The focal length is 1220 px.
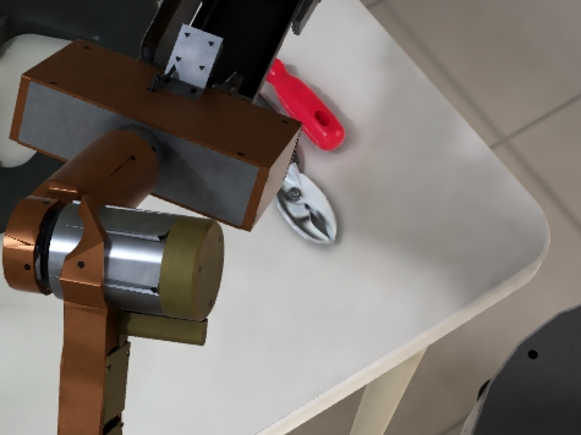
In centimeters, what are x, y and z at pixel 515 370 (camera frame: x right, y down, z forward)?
(27.2, 18.6, 147.6)

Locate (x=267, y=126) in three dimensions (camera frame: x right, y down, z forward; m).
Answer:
(-0.014, -0.055, 0.738)

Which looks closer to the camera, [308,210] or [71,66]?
[71,66]

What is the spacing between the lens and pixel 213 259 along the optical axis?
572mm

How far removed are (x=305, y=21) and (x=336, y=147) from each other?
20.4cm

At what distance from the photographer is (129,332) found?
1.896 ft

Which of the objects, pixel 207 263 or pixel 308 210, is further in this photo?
pixel 308 210

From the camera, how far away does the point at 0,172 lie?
1041mm

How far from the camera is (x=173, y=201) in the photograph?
0.71 meters

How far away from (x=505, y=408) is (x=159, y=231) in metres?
0.98

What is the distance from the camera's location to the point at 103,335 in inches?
22.33

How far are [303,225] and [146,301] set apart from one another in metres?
0.50

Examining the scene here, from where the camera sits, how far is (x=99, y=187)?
61.5cm

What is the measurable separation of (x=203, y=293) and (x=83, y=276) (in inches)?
2.19

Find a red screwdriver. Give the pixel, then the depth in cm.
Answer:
[313, 114], 108.1 cm

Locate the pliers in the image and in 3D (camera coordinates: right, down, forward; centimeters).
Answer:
(291,203), at (0.1, -1.2, 105.9)

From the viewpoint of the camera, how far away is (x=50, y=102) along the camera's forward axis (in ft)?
2.31

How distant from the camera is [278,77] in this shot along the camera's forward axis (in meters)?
1.11

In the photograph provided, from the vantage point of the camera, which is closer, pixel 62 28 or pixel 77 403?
pixel 77 403
